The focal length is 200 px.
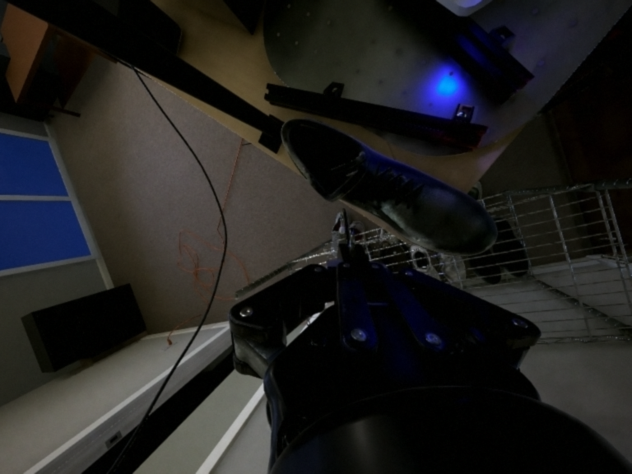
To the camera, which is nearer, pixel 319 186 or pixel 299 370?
pixel 299 370

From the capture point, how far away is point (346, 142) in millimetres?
268

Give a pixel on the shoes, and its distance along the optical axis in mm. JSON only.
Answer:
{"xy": [309, 144], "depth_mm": 313}

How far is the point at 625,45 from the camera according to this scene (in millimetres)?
245

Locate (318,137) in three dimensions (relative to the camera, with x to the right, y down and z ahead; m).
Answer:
(0.005, -0.157, 0.306)

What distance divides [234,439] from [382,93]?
973 millimetres

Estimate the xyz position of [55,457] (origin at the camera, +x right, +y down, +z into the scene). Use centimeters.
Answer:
(-110.9, 93.7, 83.2)

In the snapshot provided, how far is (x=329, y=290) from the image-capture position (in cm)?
11.6

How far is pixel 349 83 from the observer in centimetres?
30.6

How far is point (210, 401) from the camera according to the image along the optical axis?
103.6 centimetres

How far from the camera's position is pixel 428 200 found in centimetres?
23.3

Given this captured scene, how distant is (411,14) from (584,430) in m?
0.41

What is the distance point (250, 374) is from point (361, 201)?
0.697ft

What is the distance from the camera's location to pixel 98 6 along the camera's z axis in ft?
0.46

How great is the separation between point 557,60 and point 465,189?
6.26 inches

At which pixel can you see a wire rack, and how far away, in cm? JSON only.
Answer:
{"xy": [595, 186], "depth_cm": 45.9}

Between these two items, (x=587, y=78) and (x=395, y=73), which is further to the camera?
(x=587, y=78)

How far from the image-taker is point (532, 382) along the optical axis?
491 millimetres

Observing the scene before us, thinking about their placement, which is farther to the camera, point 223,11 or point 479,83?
point 223,11
